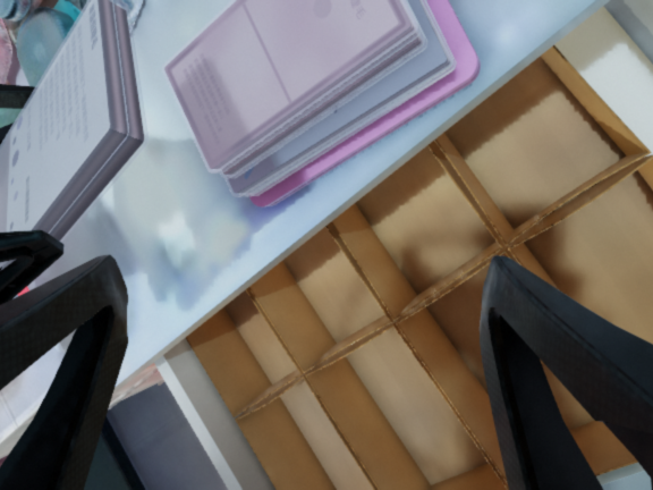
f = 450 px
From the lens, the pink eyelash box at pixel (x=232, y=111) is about 256 millimeters away.
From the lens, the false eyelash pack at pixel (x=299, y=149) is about 268 millimeters away.
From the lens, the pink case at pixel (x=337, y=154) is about 291 millimeters away.
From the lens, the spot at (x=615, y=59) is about 360 millimeters away.
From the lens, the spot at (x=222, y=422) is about 481 millimeters away.
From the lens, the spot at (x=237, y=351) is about 547 millimeters away.
